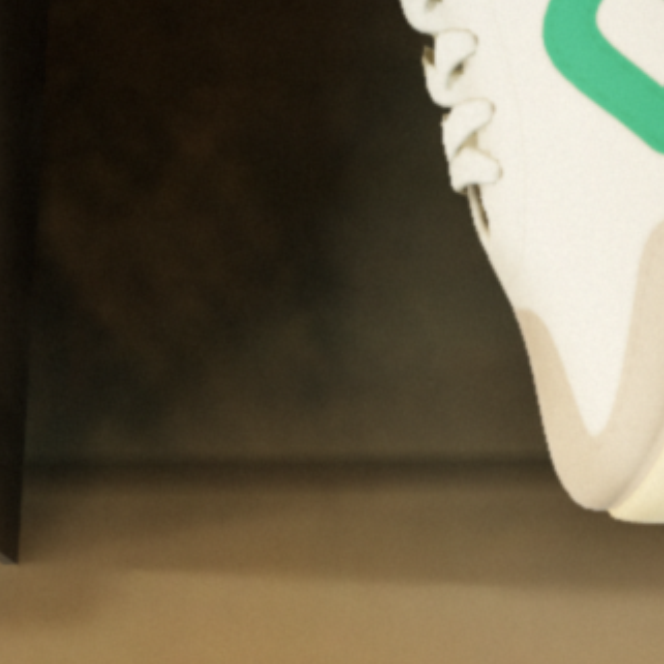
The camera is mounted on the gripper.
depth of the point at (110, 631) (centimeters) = 38.5
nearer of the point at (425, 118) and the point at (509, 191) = point at (509, 191)
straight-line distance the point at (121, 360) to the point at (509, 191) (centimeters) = 12.8
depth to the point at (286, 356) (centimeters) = 40.7
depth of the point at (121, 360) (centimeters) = 40.6
